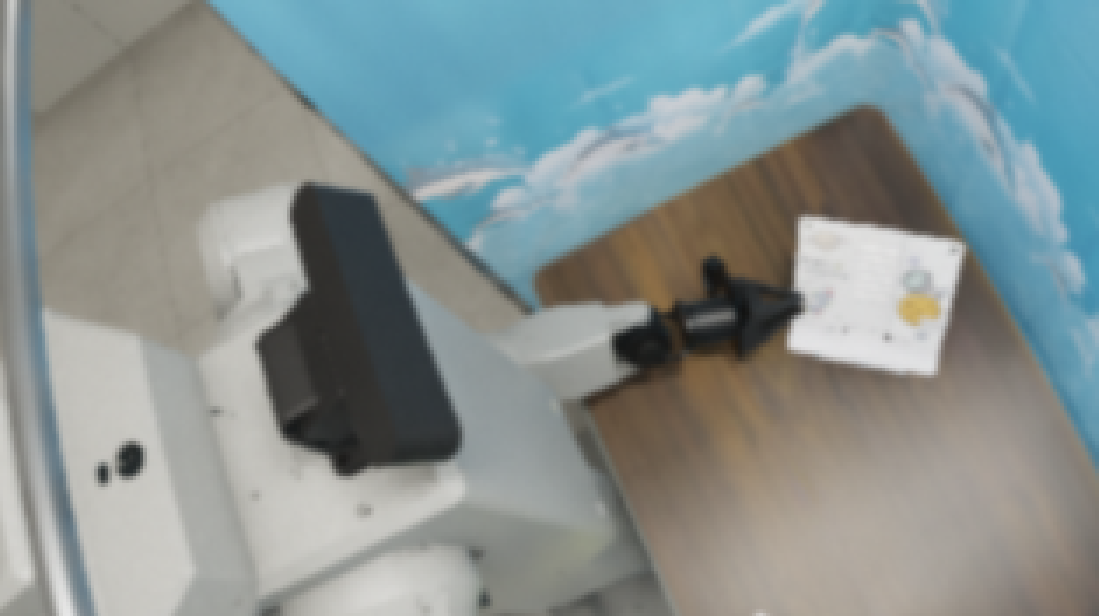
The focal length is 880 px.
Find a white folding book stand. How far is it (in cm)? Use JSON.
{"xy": [915, 316], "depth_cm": 113.8}
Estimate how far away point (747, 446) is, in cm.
119.1
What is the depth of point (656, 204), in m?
1.317
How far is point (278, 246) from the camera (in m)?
0.682
